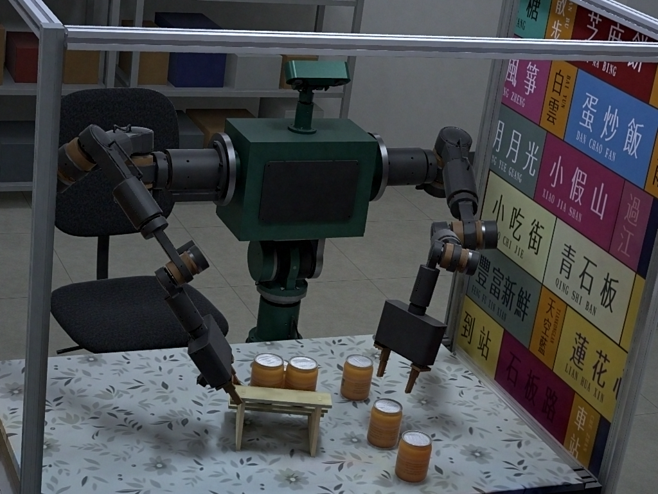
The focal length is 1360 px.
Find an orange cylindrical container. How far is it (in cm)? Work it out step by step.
Pixel: (296, 371)
Edge pixels: (285, 371), (318, 375)
Apparent size = √((318 − 285)² + (375 − 371)²) = 33 px
Real size ≈ 6.5 cm
Depth = focal length × real size / apparent size = 1360 × 6.5 / 33 = 267.9 cm
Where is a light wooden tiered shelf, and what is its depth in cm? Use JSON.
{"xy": [309, 403], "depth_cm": 269.3}
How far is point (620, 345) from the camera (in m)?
2.830
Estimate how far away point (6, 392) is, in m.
2.829
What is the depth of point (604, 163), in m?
2.855
